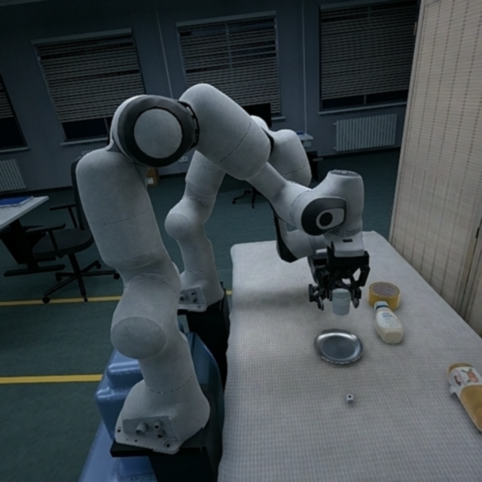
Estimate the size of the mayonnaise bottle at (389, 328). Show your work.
Actual span: about 12.4 cm
Edge pixels: (376, 308), (398, 341)
Apparent span = sqrt((398 - 376)^2 + (341 - 308)^2) = 40 px
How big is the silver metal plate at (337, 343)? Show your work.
Actual span: about 13.9 cm
Edge pixels: (313, 343), (363, 348)
Apparent span = sqrt((363 - 313)^2 + (348 - 343)^2) = 50 px
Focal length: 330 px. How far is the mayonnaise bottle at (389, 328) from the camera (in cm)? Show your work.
Depth = focal length * actual span / apparent span = 330 * 12.4 / 40 = 102.3 cm
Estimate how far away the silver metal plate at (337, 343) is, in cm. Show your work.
Depth = focal length * actual span / apparent span = 330 * 13.9 / 50 = 91.7 cm
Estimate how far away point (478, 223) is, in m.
1.049
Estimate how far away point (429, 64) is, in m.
1.178
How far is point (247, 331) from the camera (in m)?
1.064
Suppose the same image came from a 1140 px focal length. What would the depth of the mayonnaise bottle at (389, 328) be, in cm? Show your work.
Depth = focal length * actual span / apparent span = 1140 * 12.4 / 40 = 353.4 cm
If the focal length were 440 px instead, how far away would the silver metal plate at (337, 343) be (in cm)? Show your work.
Depth = focal length * actual span / apparent span = 440 * 13.9 / 50 = 122.3 cm
